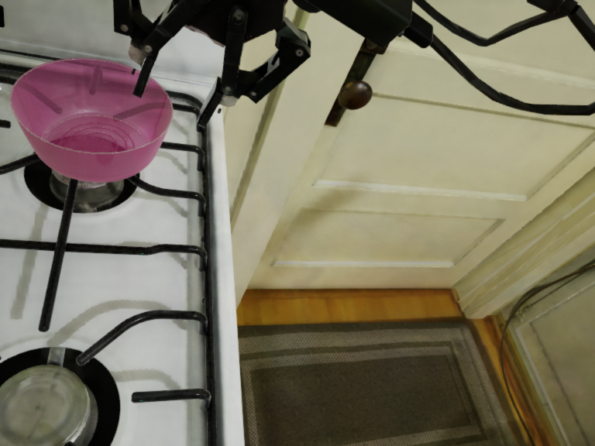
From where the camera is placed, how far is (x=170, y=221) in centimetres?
44.2

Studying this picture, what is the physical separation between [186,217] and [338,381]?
3.429 ft

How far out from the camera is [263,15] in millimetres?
303

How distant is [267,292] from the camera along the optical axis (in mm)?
1459

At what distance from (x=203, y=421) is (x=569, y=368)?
1431mm

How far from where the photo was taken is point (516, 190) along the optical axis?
4.102 ft

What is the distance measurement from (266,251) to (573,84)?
822mm

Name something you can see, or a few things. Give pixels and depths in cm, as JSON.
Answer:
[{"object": "burner grate", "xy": [204, 404], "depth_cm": 31.5}, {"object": "pink bowl", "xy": [63, 87], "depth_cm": 39.9}]

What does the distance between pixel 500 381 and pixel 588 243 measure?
55.5 centimetres

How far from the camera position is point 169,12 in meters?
0.297

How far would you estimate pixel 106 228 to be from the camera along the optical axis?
0.416m

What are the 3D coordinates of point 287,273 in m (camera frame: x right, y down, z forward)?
(-0.030, 0.157, 1.409)

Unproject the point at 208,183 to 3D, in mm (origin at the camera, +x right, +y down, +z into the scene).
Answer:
(-88, -40, 452)

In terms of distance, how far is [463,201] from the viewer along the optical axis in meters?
1.236

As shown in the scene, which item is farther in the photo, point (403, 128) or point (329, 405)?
point (329, 405)

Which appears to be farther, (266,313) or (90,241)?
(266,313)

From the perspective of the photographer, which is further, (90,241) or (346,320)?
(346,320)

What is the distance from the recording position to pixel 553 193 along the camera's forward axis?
1.279m
